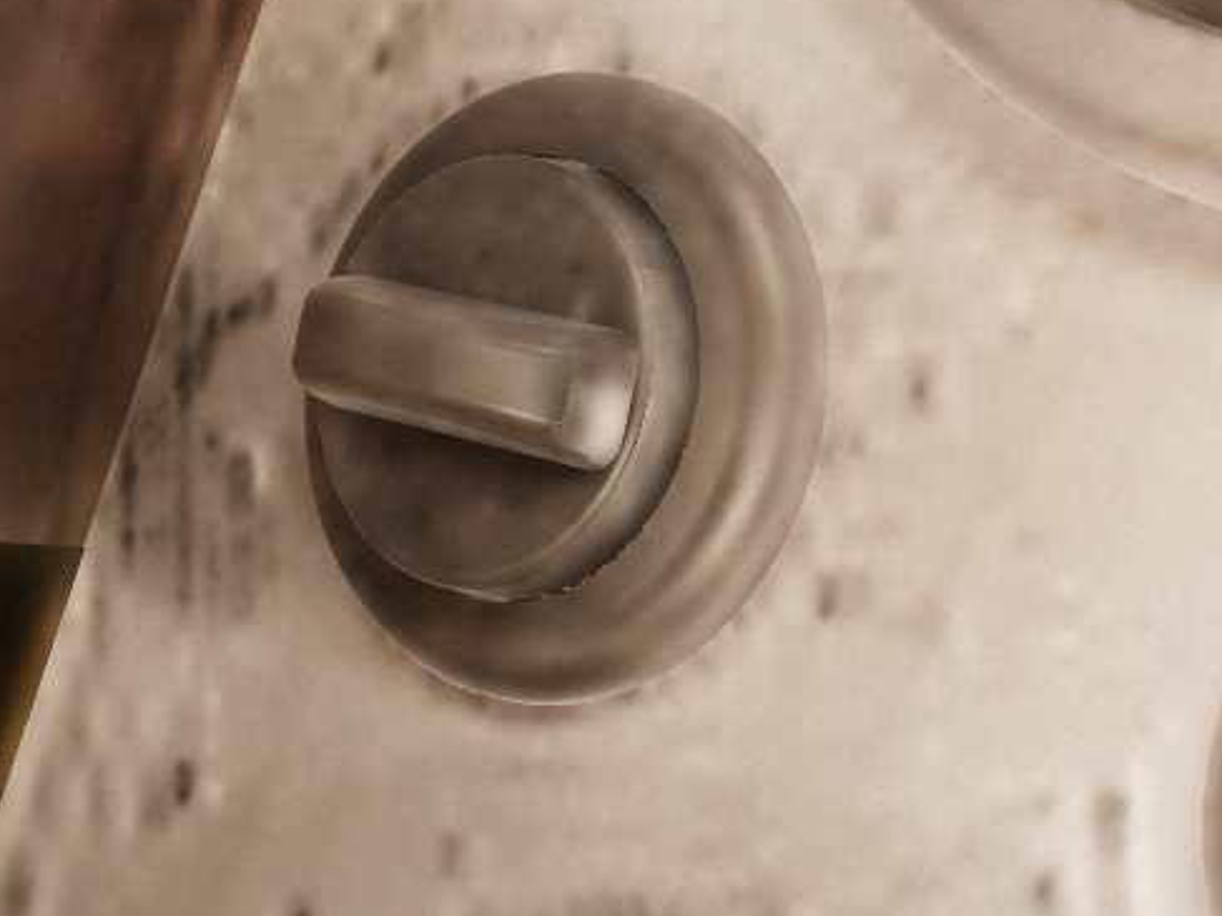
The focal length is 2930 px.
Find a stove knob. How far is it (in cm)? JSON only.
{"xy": [555, 370], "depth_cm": 22.8}
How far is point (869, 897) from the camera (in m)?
0.229
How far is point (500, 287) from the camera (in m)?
0.240
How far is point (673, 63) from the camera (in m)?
0.248
